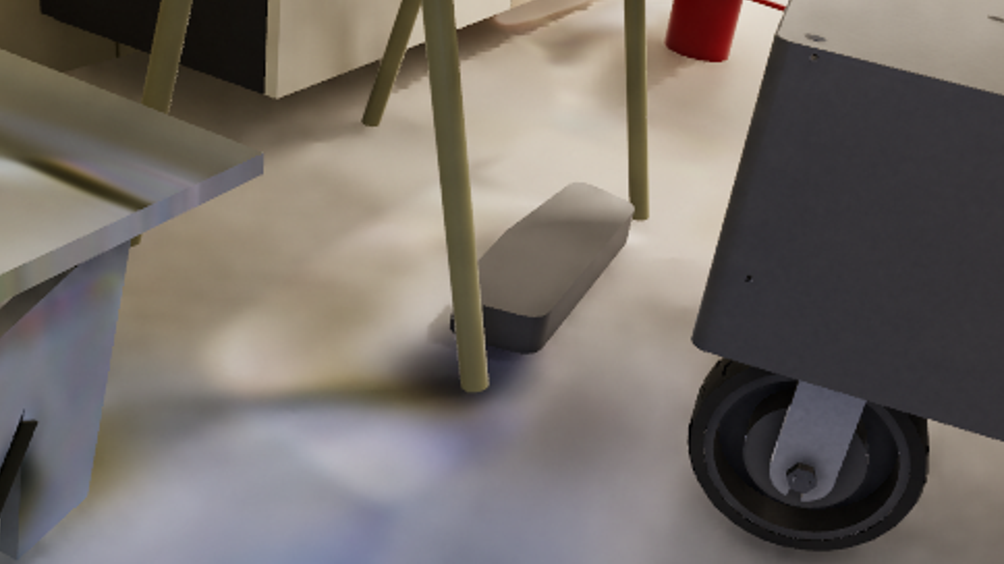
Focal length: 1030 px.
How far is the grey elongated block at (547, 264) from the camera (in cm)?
105.1
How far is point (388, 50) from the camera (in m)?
1.246
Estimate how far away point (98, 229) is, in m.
0.540
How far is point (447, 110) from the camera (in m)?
0.764
